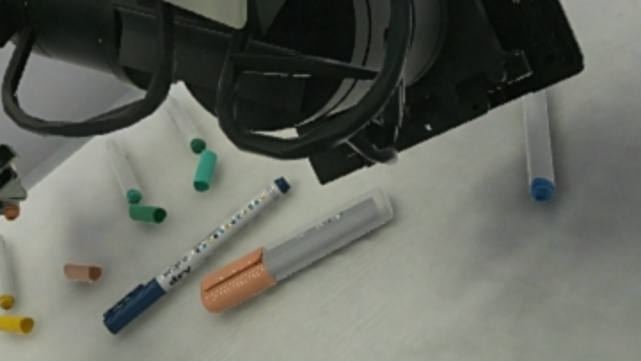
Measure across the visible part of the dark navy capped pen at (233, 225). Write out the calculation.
True span: about 10.2 cm
Endpoints: (160, 285), (287, 181)
Apparent span = sqrt((287 - 160)^2 + (285 - 181)^2) = 164 px
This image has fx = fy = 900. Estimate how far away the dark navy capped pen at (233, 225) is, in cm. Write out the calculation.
Distance = focal length * true span / apparent span = 900 * 10.2 / 164 = 56.0 cm
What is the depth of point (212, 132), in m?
0.67
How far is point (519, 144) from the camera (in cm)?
47.3
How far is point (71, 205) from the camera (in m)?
0.72
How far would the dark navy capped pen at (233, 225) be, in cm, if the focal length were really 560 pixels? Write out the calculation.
Distance = focal length * true span / apparent span = 560 * 10.2 / 164 = 34.8 cm
